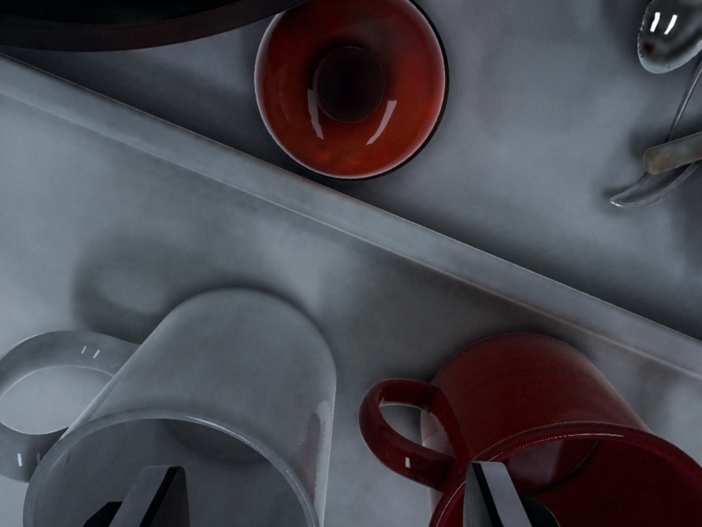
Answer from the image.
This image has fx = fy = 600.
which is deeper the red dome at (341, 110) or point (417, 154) Point (417, 154) is the farther one.
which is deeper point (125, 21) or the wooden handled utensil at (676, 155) The wooden handled utensil at (676, 155) is the farther one.
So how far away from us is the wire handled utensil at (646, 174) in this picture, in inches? It's roughly 9.1 in from the lens.
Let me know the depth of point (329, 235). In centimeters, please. Its depth is about 23.5 cm.
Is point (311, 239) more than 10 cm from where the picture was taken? Yes
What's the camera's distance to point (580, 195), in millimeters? Maybe 235 mm.
